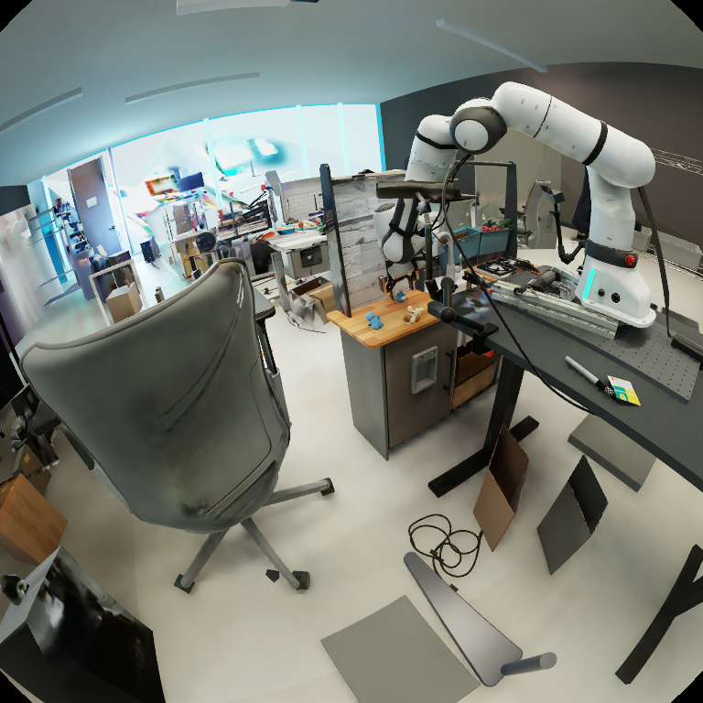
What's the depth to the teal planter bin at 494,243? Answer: 143.5 cm
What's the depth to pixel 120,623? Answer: 54.4 cm
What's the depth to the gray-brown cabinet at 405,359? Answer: 107.4 cm
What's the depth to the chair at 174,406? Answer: 51.8 cm
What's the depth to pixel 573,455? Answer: 113.6 cm
